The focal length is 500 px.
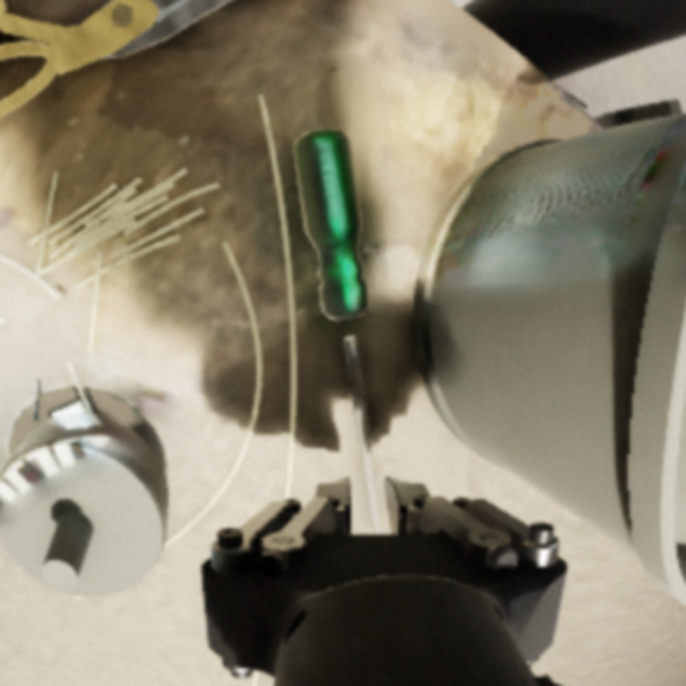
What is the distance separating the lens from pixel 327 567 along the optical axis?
11.4cm

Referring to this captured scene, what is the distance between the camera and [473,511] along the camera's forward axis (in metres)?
0.142

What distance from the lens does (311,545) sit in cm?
12.8

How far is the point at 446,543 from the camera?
0.423 ft

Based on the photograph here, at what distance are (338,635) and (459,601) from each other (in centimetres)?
2.3

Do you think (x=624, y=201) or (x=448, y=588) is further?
(x=624, y=201)

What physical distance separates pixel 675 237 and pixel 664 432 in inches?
1.97

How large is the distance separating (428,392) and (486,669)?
207 millimetres

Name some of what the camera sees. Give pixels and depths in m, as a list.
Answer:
- grey round metal housing [603,255]: 0.135 m
- small grey rotor [113,491]: 0.181 m
- yellow handled scissors [93,39]: 0.171 m
- green screwdriver [340,223]: 0.210 m

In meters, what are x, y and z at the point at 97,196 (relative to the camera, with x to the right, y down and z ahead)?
(-0.109, -0.065, 0.197)

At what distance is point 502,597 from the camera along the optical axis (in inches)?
3.83

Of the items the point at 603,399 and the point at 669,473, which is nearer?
the point at 669,473

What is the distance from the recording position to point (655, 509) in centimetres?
11.3

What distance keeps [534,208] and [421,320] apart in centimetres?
8.6

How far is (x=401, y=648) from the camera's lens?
0.062m

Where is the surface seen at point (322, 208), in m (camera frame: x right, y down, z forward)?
(-0.009, -0.057, 0.208)

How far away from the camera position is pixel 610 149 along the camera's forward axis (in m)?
0.155

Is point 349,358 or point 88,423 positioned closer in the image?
point 88,423
